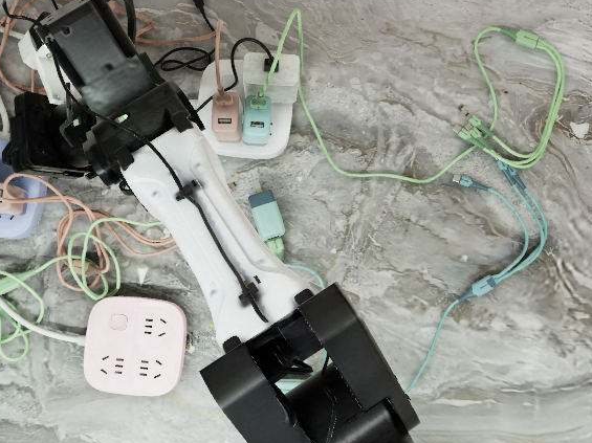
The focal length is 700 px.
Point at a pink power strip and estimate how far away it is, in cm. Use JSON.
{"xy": [154, 331], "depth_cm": 70.9}
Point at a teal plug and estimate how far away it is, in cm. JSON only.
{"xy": [263, 217], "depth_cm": 70.9}
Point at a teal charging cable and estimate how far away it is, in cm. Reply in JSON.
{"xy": [489, 284], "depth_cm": 74.1}
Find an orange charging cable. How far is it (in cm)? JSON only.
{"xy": [63, 227], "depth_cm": 73.9}
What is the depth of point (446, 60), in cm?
76.8
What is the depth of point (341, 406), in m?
0.414
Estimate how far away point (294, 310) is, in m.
0.388
